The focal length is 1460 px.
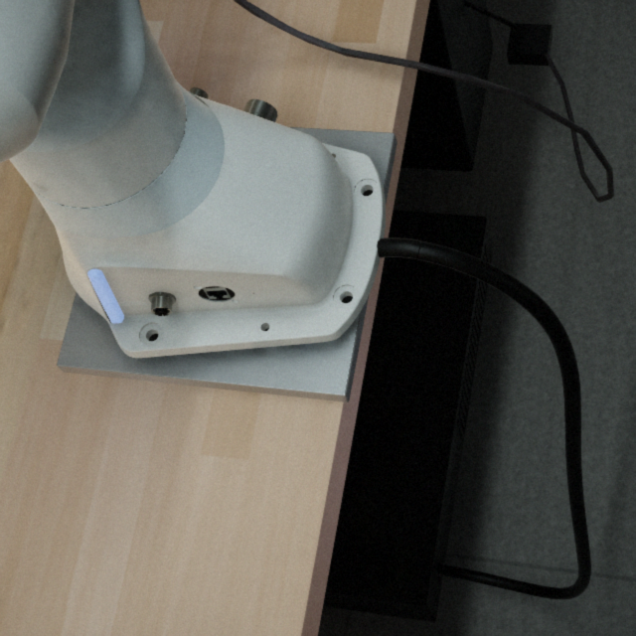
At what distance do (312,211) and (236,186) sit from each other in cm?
5.4

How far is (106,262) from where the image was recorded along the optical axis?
35.96 inches

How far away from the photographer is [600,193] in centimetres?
186.3

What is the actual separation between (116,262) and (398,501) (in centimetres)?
81.3

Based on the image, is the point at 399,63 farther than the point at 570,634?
No

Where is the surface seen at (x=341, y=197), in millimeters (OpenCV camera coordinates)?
(15, -79, 958)

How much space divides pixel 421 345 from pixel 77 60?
3.241 feet

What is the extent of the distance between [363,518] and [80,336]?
711 millimetres

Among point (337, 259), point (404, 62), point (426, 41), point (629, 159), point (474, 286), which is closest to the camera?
point (337, 259)

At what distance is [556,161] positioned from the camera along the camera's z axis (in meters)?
1.895

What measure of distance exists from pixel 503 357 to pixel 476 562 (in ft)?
0.852

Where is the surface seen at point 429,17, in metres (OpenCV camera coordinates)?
(0.122, -0.328, 1.594)

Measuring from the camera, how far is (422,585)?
1.613m

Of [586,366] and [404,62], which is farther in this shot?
[586,366]

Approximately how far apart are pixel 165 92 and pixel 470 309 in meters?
0.941

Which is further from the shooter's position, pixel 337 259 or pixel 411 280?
pixel 411 280

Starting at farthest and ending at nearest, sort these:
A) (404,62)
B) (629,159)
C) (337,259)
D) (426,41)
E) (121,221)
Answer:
(629,159) > (426,41) > (404,62) > (337,259) > (121,221)

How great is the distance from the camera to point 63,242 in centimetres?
95.4

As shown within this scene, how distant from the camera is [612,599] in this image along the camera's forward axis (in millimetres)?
1654

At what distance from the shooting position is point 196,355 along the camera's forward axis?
992 millimetres

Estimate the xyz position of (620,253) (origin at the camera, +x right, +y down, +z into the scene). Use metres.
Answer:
(0.378, -0.080, 1.824)

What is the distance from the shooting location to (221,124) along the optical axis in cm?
91.8

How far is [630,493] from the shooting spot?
1.699 meters
